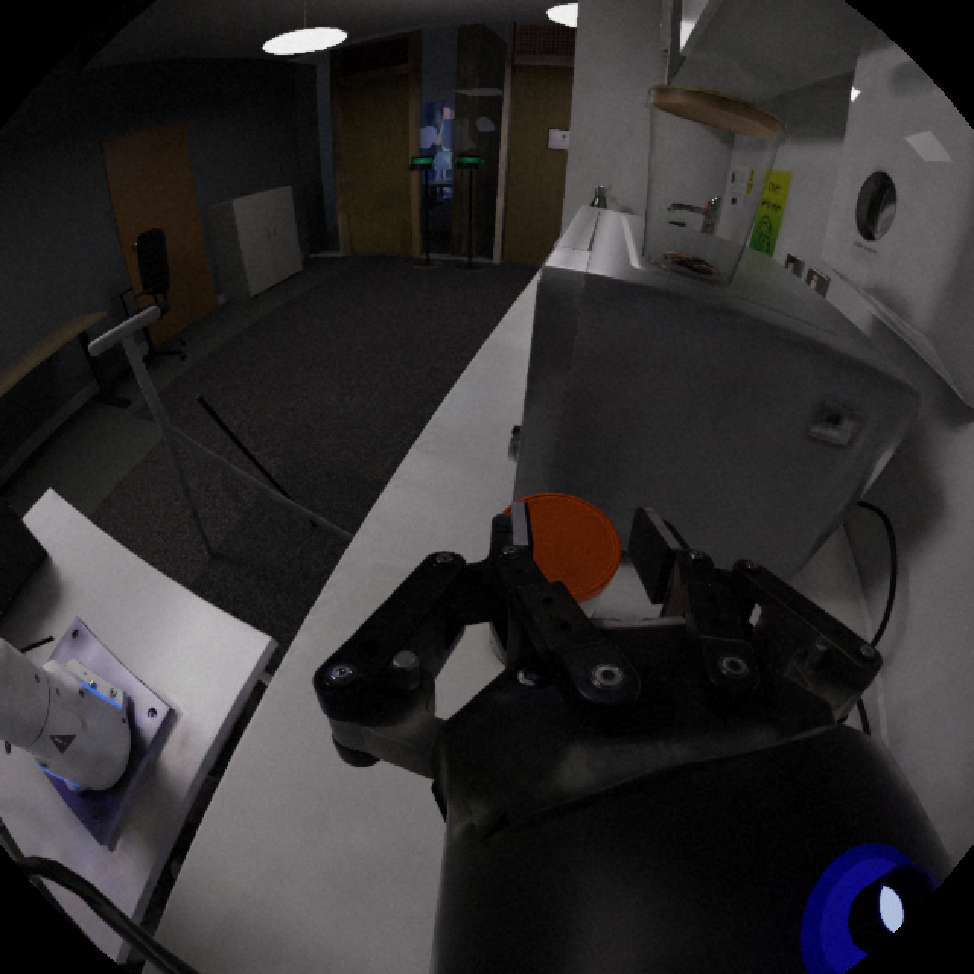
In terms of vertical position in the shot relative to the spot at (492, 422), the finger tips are further down.
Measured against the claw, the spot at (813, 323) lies right.
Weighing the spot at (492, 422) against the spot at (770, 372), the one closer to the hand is the spot at (770, 372).
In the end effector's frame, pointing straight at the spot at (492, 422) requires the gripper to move down.
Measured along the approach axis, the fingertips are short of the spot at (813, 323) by 11cm.
